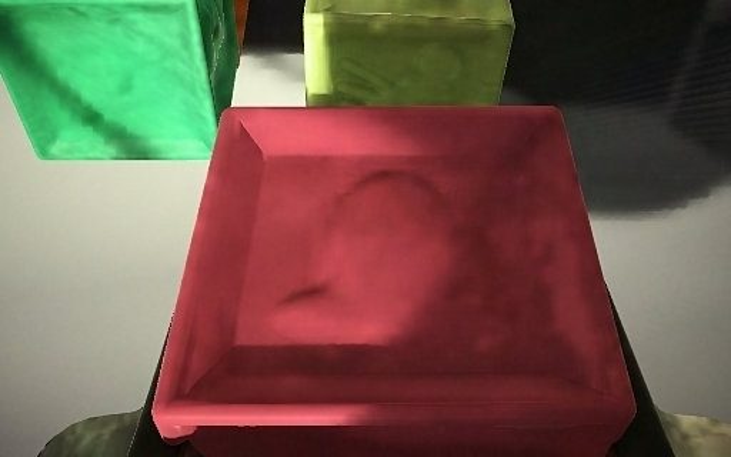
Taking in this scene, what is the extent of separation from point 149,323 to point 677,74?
13.34 inches

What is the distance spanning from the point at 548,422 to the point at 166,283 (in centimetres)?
37.9

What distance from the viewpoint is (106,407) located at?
0.546 meters

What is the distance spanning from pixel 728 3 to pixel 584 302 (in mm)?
261

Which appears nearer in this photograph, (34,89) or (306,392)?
(306,392)

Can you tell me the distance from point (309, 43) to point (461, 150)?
0.277 ft

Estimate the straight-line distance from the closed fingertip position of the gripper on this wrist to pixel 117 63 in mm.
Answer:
110

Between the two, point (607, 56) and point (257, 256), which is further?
point (607, 56)

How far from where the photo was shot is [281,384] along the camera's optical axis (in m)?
0.083

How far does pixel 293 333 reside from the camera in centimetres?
8.9

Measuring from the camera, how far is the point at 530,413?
0.078m

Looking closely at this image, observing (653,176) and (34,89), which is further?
(653,176)

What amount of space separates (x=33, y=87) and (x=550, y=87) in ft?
0.725

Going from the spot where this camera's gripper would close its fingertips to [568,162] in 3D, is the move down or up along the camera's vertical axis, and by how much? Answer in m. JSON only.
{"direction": "up", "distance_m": 0.021}

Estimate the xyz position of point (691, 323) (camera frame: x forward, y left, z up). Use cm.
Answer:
(47.6, -21.7, -6.3)

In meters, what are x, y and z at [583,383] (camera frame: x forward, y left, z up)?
(0.083, -0.025, -0.018)

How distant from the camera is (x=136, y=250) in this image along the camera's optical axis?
16.01 inches

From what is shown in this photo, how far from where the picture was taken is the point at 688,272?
43.4cm

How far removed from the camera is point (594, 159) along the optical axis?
0.361 metres

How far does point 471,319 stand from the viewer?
0.090 metres

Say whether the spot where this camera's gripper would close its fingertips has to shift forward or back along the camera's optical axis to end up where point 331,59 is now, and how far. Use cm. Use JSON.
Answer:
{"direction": "forward", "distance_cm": 7.2}

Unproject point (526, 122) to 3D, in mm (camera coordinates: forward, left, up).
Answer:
(112, -25, 17)

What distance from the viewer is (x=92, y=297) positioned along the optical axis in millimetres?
440

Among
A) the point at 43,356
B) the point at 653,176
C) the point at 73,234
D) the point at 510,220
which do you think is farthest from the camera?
the point at 43,356

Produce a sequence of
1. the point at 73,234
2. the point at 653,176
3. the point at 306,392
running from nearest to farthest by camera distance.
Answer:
the point at 306,392, the point at 653,176, the point at 73,234

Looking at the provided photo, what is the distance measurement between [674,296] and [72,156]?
1.241 ft

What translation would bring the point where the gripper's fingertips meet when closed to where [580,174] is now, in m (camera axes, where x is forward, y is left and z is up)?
(0.251, -0.107, 0.039)
